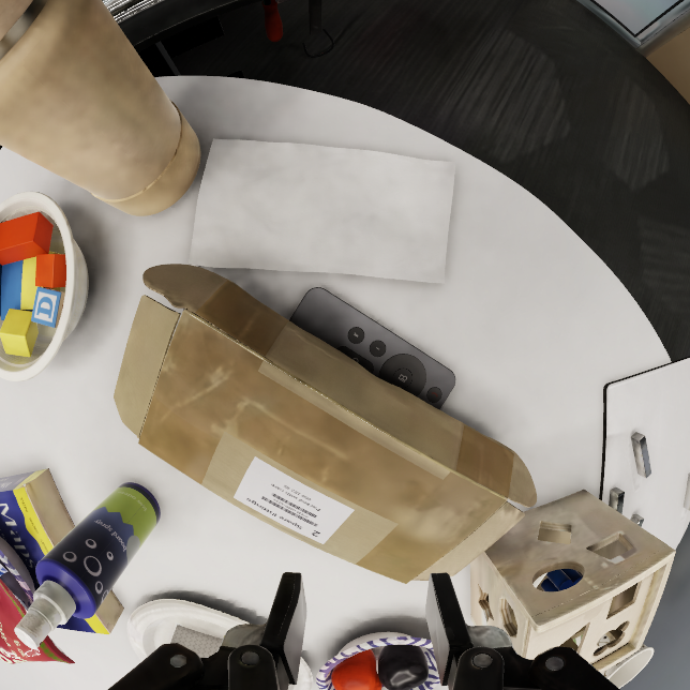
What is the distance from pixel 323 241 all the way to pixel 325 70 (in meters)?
1.100

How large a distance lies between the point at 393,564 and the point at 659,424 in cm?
34.4

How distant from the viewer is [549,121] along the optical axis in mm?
1044

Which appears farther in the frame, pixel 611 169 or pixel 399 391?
pixel 611 169

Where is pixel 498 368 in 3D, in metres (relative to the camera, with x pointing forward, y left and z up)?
(0.301, -0.133, -0.020)

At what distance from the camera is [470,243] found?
0.954 ft

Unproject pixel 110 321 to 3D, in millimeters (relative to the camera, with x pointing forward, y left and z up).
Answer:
(279, 206, 19)

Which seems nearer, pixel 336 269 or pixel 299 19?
pixel 336 269

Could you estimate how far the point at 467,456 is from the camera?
0.756 feet

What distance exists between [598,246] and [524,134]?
0.492m

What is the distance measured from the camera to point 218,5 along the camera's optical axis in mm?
254

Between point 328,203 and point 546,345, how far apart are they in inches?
9.05

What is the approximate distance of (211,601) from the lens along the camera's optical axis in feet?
1.002

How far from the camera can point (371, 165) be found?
27.4 cm

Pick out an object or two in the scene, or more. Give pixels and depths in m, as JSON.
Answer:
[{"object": "whiteboard spray bottle", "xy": [123, 511], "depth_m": 0.244}, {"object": "brown cardboard box", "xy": [385, 505], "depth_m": 0.230}, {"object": "tan water bottle", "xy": [111, 131], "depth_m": 0.152}]

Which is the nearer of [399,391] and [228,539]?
[399,391]

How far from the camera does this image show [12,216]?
0.217 metres

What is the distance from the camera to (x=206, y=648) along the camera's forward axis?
0.931 feet
